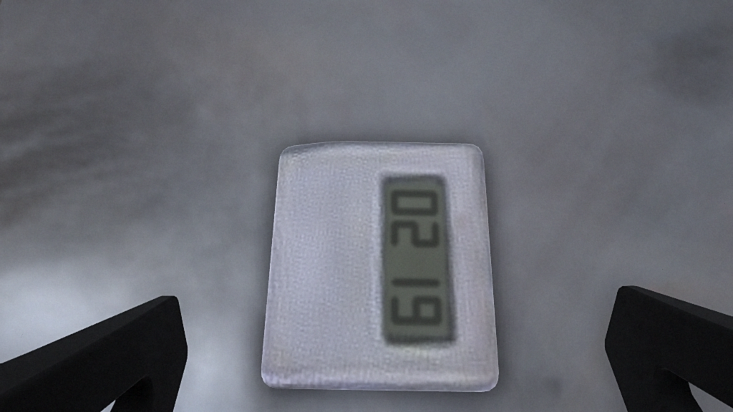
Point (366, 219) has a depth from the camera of 11.5 centimetres.
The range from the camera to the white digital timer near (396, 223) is 11.5 centimetres.
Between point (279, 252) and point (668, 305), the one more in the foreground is point (668, 305).
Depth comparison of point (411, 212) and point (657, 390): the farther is point (411, 212).
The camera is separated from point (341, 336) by 10.6 centimetres.
